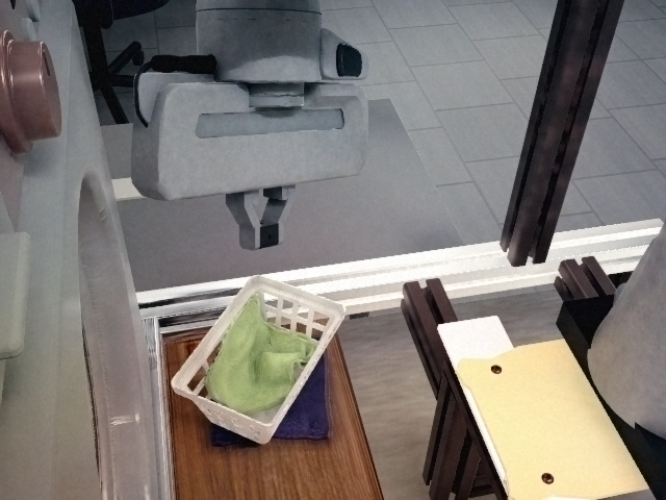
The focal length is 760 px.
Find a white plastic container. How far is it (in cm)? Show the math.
Pixel: (269, 420)
Endpoints: (212, 422), (297, 287)
Size in pixels = sqrt((297 - 212)^2 + (422 - 287)^2) = 160 px
Real size: about 14.6 cm
Depth = focal length * real size / size in pixels = 760 * 14.6 / 160 = 69.3 cm
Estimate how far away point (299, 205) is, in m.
1.13
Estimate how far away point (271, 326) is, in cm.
72.8
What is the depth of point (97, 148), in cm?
49.5
